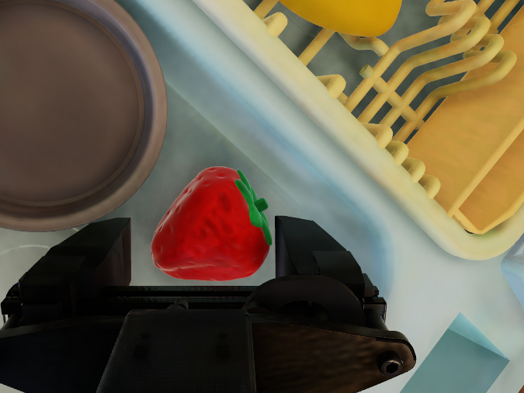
What does the red toy at pixel (219, 247) measure across?
Answer:
39 mm
Give the depth of the yellow dish rack at pixel (479, 167) relative to the camera.
Answer:
160 mm
